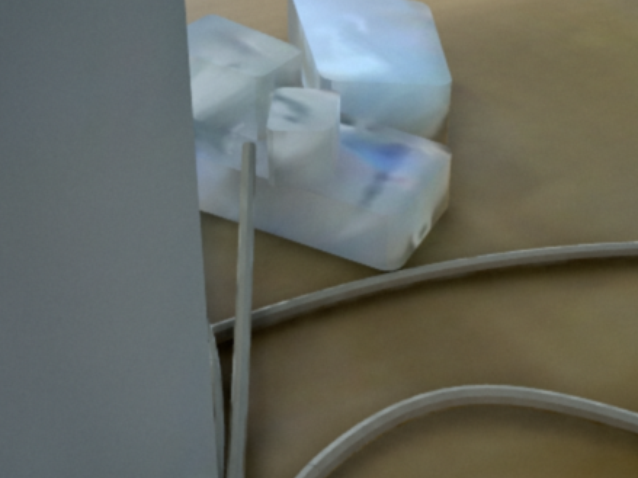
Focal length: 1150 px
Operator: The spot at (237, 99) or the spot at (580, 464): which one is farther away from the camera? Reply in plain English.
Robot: I think the spot at (237, 99).
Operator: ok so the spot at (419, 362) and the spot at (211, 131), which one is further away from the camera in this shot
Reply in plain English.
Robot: Probably the spot at (211, 131).
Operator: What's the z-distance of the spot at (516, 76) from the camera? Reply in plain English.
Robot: Approximately 648 mm.
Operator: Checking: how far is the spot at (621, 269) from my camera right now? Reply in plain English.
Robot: Maybe 487 mm.
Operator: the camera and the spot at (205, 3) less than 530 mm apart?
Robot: No.
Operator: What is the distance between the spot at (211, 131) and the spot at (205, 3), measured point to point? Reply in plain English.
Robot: roughly 228 mm
